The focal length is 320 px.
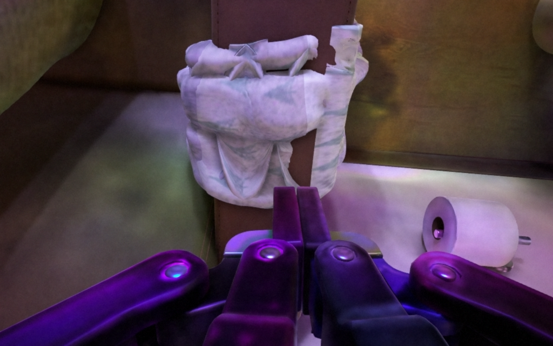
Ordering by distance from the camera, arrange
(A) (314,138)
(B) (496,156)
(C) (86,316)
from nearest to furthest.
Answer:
(C) (86,316) < (A) (314,138) < (B) (496,156)

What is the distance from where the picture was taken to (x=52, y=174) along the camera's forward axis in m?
0.34

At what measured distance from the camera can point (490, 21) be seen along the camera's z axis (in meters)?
0.85

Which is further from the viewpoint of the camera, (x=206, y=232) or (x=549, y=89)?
(x=549, y=89)

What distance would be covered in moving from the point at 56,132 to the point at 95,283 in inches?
8.74

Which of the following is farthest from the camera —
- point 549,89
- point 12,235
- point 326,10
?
point 549,89

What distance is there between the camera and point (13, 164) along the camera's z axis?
0.34 meters

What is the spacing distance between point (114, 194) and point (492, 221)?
564 millimetres

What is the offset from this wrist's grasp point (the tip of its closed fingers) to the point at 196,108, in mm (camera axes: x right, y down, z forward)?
(-69, -64, 134)

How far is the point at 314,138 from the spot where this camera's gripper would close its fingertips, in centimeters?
15.4

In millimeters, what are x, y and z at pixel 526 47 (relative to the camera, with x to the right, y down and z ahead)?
(695, -347, 877)

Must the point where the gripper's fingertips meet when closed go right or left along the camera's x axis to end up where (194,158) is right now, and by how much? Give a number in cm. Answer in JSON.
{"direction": "left", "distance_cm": 7.8}

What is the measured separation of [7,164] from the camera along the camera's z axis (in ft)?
1.12

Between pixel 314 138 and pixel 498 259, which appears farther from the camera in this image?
pixel 498 259

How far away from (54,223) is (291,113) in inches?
9.82

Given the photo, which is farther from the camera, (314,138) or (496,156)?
(496,156)

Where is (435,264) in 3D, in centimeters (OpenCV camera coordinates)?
(3.2, 1.8, 6.3)

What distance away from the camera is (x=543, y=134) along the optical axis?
1.00 m

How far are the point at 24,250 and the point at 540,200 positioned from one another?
1073 millimetres

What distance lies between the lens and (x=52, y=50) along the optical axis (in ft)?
1.07

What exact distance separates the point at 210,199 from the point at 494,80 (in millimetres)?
957

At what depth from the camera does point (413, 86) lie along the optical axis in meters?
0.93

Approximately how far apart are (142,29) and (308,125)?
34.0 centimetres

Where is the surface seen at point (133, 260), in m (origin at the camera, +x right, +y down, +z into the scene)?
(-0.130, 0.079, 0.286)

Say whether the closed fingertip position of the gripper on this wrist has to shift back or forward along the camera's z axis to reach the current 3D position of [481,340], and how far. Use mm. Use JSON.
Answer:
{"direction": "back", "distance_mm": 49}

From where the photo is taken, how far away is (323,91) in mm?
237

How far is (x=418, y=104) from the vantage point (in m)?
0.96
